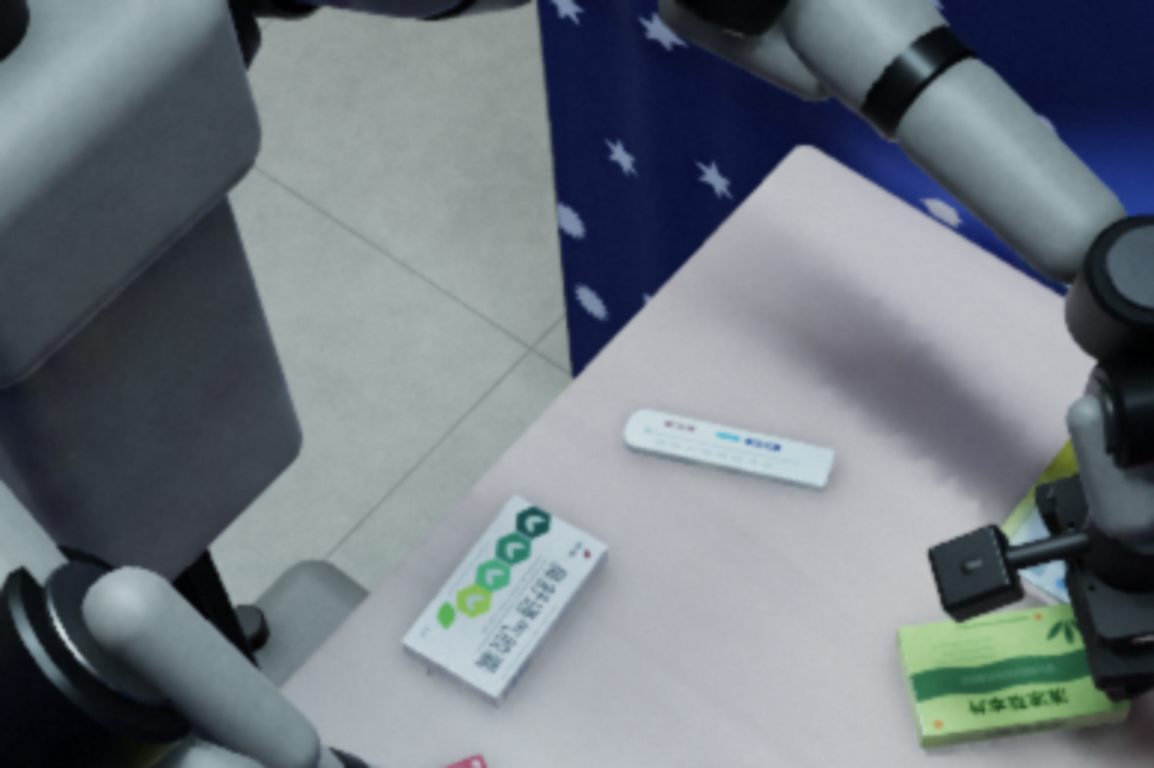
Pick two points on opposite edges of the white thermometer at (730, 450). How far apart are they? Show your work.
Physical size ~ 13.7 cm
Edges: (626, 428), (830, 472)
Apparent size = sqrt((830 - 626)**2 + (472 - 428)**2) = 209 px
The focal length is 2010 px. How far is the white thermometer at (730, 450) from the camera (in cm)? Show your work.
Depth = focal length * physical size / apparent size = 2010 * 13.7 / 209 = 131.8 cm
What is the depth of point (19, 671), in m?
0.682
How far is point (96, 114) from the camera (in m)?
0.856
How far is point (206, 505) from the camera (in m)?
1.164
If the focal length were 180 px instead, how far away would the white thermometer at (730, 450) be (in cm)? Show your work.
Depth = focal length * physical size / apparent size = 180 * 13.7 / 209 = 11.8 cm
